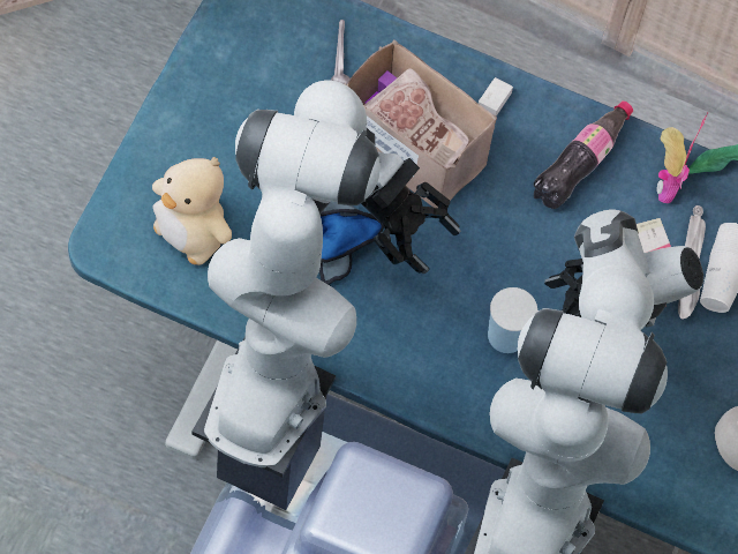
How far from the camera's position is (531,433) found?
404.9 cm

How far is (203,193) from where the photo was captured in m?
4.488

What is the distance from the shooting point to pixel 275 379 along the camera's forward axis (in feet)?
14.325

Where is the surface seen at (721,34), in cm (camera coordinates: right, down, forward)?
(72.9, -50.2, 550.8)

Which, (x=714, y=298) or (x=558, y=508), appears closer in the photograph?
(x=558, y=508)

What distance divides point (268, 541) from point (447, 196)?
0.700 metres

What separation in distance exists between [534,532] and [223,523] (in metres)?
0.690

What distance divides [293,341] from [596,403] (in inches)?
21.88

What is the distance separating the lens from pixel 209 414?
4475 mm

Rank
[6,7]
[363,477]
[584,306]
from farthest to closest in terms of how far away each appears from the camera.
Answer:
[6,7] → [363,477] → [584,306]

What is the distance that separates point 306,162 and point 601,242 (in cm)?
47.1

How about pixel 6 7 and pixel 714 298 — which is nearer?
pixel 714 298

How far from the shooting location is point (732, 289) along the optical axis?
4.605m

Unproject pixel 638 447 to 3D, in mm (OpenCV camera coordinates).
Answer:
(414, 262, 4095)

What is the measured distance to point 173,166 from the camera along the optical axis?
4.515 metres

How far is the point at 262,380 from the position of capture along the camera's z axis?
4381mm

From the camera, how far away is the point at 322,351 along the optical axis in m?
4.174
